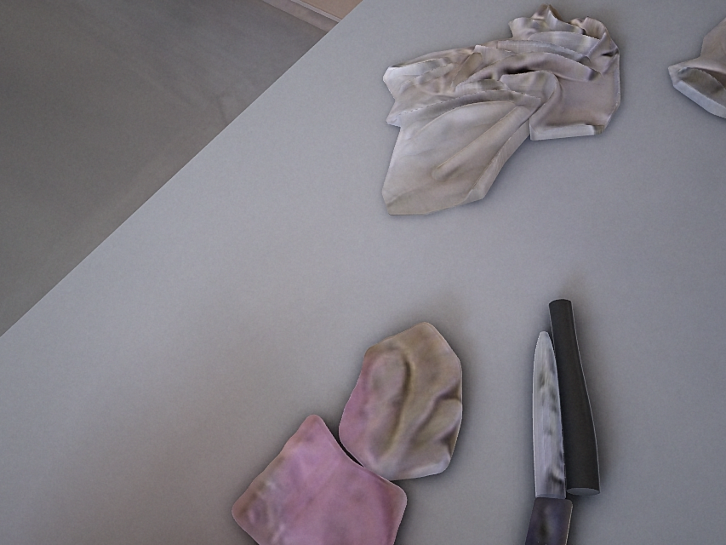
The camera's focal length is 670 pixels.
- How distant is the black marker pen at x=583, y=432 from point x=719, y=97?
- Somewhere around 13.1 in.
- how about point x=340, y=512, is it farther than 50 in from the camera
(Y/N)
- N
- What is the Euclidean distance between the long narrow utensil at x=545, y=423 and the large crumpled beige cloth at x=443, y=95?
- approx 13.8 in
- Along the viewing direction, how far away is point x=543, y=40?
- It's roughly 26.4 in from the lens.
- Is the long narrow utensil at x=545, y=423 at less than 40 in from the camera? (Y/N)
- Y
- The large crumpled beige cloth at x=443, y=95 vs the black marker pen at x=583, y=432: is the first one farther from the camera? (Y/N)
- Y
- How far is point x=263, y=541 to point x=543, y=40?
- That's roughly 20.8 in.
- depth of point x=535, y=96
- The camera is 25.4 in from point x=535, y=96.
